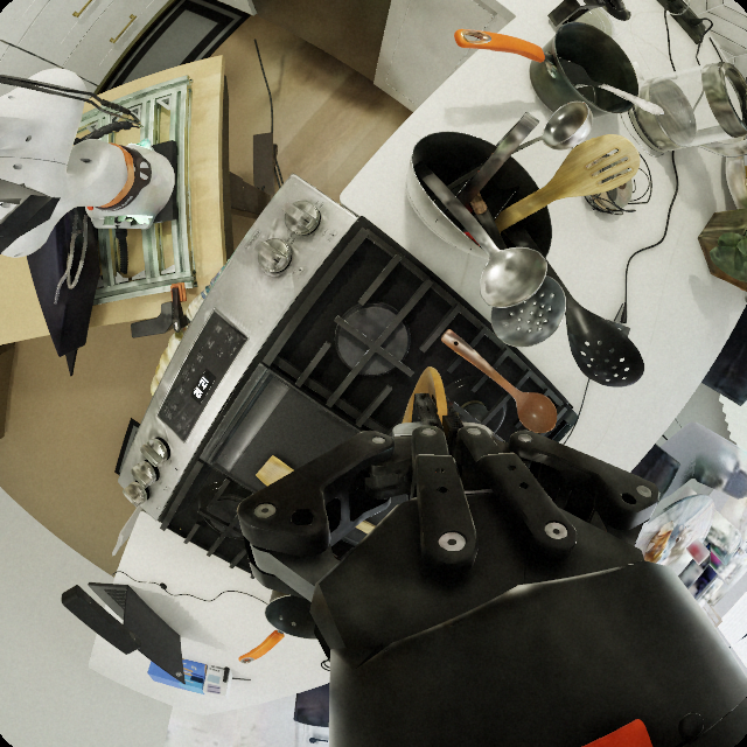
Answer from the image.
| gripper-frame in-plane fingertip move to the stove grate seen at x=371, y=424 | 0.02 metres left / 0.21 metres down |
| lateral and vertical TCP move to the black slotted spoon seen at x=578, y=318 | 0.21 metres right / 0.02 metres up |
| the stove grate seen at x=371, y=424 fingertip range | 0.45 metres |
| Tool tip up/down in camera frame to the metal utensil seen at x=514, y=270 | up |
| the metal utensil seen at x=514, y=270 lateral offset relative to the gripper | 0.13 metres right |
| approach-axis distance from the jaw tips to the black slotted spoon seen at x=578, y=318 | 0.19 metres |
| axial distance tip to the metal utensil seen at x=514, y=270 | 0.21 metres |
